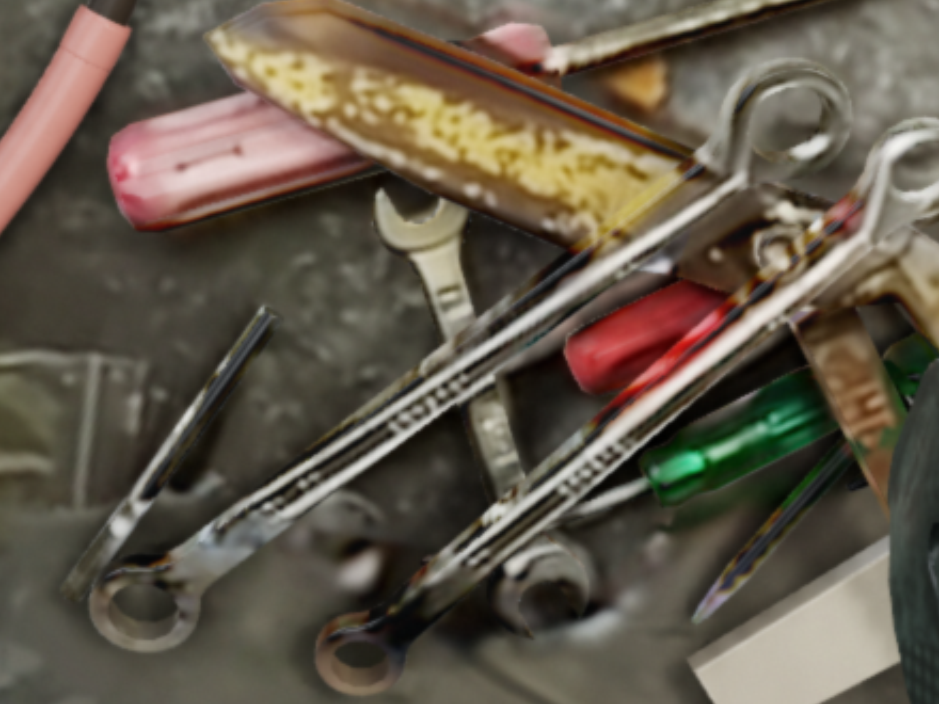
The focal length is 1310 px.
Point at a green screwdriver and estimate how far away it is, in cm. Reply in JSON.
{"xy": [765, 410], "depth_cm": 33.3}
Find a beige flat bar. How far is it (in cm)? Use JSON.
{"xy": [822, 617], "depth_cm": 34.9}
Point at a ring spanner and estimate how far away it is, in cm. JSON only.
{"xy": [724, 329], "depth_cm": 30.6}
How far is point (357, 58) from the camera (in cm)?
29.8
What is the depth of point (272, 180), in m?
0.315
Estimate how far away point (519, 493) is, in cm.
32.9
